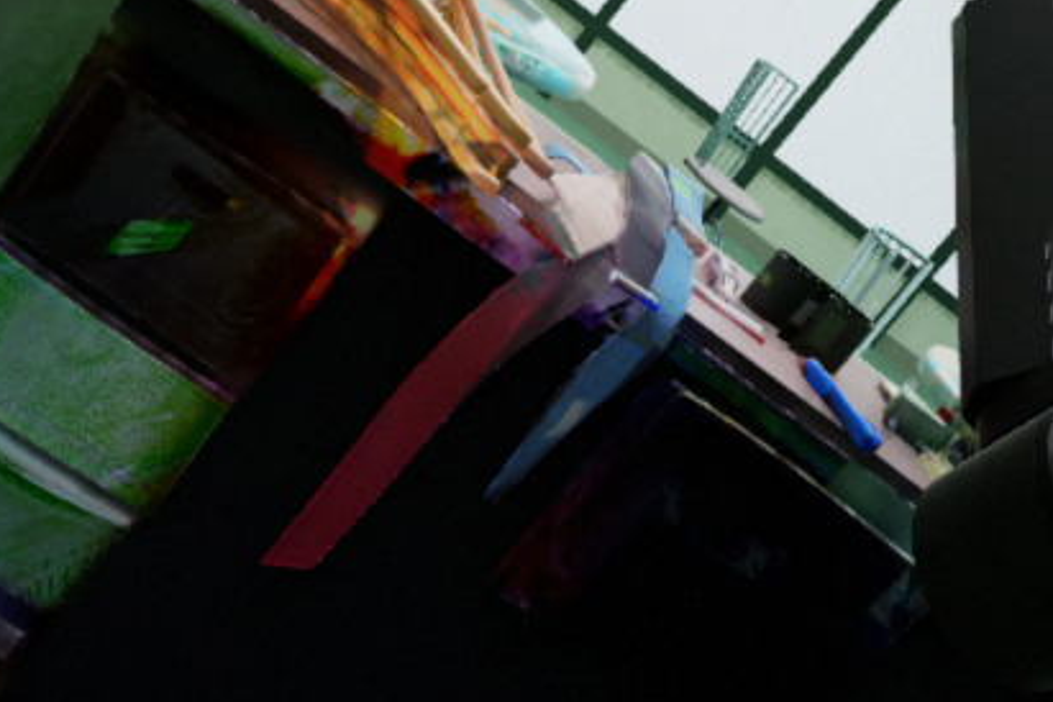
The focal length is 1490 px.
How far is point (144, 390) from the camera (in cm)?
117.3
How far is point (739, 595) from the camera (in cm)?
120.1
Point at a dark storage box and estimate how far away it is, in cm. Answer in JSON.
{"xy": [172, 252], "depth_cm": 114.4}
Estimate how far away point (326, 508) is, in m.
1.148
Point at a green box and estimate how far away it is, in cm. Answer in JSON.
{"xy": [1, 334], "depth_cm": 116.4}
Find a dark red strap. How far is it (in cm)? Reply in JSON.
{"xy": [544, 301], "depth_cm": 112.2}
